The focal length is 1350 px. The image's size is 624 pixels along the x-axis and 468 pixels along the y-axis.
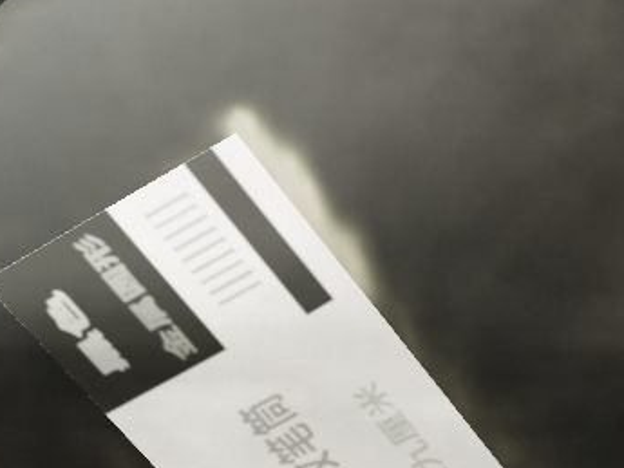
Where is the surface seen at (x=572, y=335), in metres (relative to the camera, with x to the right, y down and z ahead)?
(0.022, 0.008, 0.113)

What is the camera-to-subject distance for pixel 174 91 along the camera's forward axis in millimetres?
103

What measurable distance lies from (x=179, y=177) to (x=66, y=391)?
0.023m

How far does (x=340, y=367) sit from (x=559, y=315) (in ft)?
0.062

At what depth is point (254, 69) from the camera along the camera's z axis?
0.102 m

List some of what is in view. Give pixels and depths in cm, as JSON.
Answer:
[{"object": "black mesh pen cup", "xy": [384, 308], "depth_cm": 11.2}]

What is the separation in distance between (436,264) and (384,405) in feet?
0.048

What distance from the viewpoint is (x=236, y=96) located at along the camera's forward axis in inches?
4.05

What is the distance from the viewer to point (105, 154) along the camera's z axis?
10.5 cm

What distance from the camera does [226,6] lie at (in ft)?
0.326

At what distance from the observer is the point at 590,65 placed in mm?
101

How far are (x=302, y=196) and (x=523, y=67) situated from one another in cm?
2.0

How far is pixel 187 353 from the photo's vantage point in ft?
0.375

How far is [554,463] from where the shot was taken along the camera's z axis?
11.9 cm

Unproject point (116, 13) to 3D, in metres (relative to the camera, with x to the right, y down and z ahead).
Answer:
(-0.014, -0.016, 0.100)
